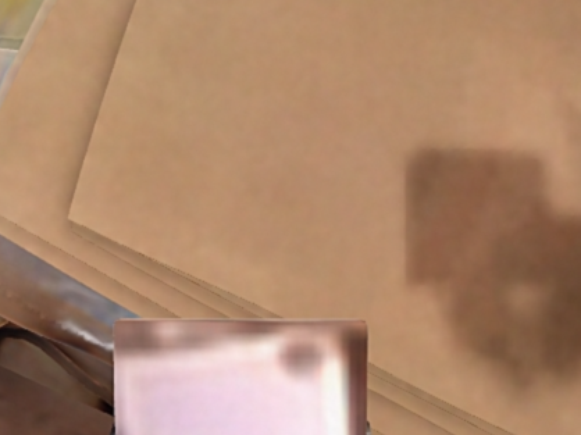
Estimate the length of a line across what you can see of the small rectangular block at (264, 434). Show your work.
Physical span: about 4.5 cm
Endpoints: (115, 434), (366, 434)
Apparent span = 366 - 115 = 251 px
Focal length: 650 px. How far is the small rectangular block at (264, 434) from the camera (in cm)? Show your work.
Depth = focal length * physical span / apparent span = 650 * 4.5 / 251 = 11.7 cm
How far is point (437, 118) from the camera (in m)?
0.228
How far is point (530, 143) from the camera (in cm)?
22.8
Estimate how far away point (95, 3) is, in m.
0.234
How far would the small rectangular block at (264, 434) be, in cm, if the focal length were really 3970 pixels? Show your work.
Depth = focal length * physical span / apparent span = 3970 * 4.5 / 251 = 71.2 cm
